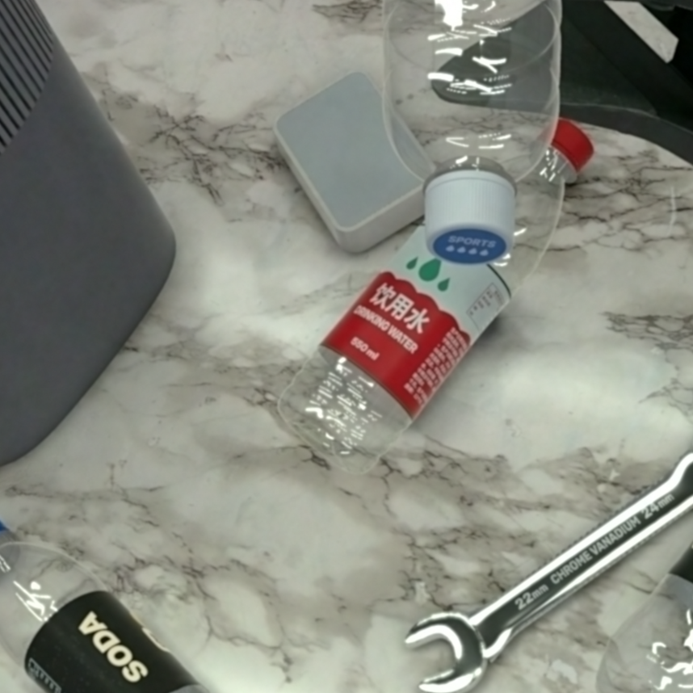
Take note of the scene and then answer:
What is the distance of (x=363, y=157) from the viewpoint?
0.891 m

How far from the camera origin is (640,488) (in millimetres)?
775

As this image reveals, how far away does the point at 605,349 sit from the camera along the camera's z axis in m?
0.816

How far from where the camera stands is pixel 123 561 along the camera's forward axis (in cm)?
84.1

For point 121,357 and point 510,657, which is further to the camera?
point 121,357

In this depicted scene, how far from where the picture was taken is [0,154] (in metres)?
0.736

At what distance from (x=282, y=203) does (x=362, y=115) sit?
74 mm

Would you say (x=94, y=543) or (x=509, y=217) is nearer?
(x=509, y=217)

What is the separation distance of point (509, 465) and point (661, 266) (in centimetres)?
14.4

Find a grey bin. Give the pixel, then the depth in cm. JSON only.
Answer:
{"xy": [90, 219], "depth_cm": 82.1}

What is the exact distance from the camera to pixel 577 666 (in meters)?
0.742

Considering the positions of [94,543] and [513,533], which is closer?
[513,533]

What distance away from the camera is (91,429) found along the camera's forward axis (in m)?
0.886

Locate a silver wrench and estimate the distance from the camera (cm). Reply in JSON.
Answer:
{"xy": [605, 542], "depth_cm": 75.9}

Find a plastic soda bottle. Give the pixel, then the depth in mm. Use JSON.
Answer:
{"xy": [117, 663], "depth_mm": 750}

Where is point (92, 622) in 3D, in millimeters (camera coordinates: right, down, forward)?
(-130, 142, 766)

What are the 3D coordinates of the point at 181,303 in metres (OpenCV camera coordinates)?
(-0.100, -0.026, 0.909)

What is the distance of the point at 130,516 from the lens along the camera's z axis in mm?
852

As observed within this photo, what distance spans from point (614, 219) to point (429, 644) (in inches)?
10.50

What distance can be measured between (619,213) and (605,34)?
27.5 cm
